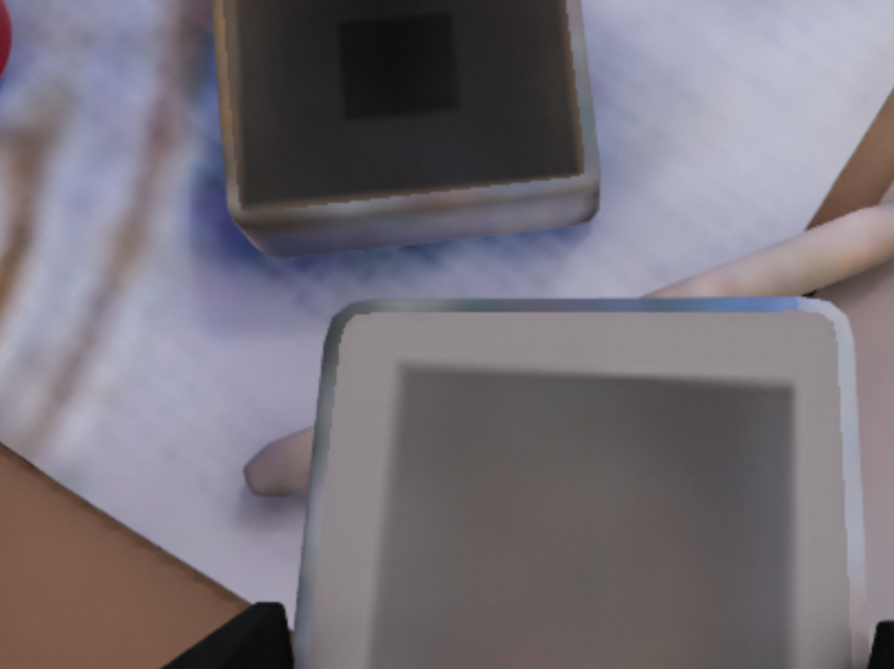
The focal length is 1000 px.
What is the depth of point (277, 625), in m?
0.105
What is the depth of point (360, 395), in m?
0.118
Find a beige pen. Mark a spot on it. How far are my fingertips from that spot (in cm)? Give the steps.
Where the fingertips would meet: at (578, 655), depth ≈ 11.0 cm
Beige pen: at (765, 268), depth ≈ 18.4 cm
Ahead = object depth − fingertip depth = 18.4 − 11.0 = 7.4 cm
Right of the fingertips ≈ 3.5 cm
Down from the fingertips ≈ -5.2 cm
Distance = √(ahead² + right² + down²) = √(7.4² + 3.5² + (-5.2)²) = 9.7 cm
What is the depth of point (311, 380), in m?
0.193
